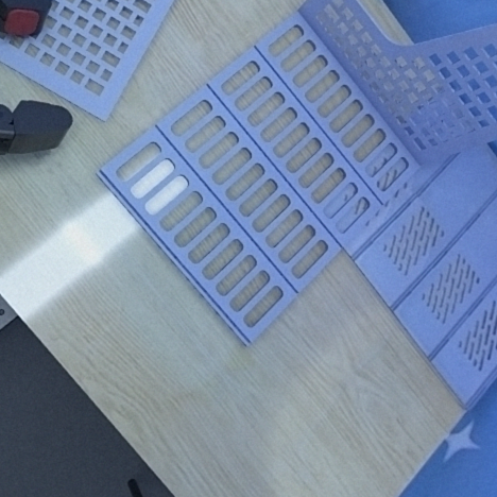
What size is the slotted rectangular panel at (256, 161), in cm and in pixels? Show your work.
True size ≈ 25.1 cm
Edge pixels: (196, 92), (336, 253)
Size in the image = sqrt((336 - 196)^2 + (253 - 92)^2) = 213 px
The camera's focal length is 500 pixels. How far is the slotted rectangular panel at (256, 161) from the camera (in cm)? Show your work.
Depth = focal length * true size / size in the image = 500 * 25.1 / 213 = 58.9 cm
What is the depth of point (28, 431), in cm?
117.2
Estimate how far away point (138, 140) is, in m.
0.55
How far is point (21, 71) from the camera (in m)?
0.52
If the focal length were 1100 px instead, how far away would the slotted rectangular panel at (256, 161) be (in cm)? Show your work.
Depth = focal length * true size / size in the image = 1100 * 25.1 / 213 = 129.6 cm
